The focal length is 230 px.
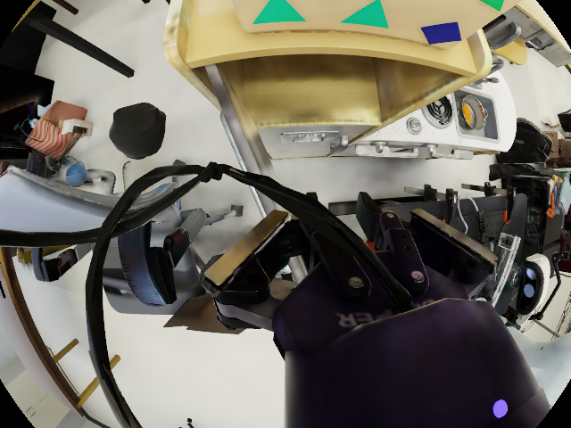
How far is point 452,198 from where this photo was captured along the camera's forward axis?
1.318 ft

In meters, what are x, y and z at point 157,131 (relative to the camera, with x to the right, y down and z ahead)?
(-0.037, -0.024, 0.056)

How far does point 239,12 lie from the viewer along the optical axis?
10.3cm

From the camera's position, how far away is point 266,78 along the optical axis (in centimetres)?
37.4

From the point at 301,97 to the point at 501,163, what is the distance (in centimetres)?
159.2

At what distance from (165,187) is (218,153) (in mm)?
524

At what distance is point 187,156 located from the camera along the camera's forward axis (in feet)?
3.709

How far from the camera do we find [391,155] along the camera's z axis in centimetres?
69.5

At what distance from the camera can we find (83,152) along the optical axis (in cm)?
112.3

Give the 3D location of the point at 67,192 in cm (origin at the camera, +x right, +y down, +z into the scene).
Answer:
(-39.4, -3.9, 27.4)

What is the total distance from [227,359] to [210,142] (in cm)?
142.2

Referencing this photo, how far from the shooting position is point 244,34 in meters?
0.133

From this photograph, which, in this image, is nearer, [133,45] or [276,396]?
[133,45]

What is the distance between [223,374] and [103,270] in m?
1.201

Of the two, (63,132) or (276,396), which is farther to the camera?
(276,396)

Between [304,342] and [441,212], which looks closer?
[304,342]

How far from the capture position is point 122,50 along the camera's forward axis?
1010mm

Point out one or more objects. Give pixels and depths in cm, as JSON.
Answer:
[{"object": "toy kitchen door", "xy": [239, 136], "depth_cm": 15.9}, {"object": "silver pot", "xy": [477, 115], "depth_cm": 57.5}]
